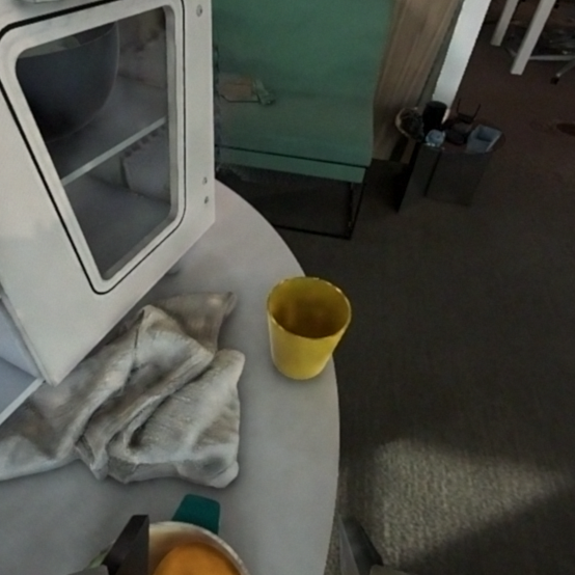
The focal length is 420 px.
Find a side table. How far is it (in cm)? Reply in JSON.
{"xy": [427, 161], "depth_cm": 185.4}
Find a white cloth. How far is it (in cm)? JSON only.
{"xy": [181, 373], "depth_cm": 36.6}
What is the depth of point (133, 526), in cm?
13.7
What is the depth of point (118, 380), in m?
0.35
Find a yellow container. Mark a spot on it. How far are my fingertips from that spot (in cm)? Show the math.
Where the fingertips would meet: at (243, 533), depth: about 15.2 cm
Yellow container: at (306, 304), depth: about 43.3 cm
Forward = object depth - fingertip depth = 43.3 - 15.2 = 28.1 cm
Right of the fingertips: about 6.0 cm
Down from the fingertips: about -5.6 cm
Distance = sqrt(forward^2 + right^2 + down^2) = sqrt(28.1^2 + 6.0^2 + (-5.6)^2) = 29.3 cm
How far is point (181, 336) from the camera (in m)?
0.38
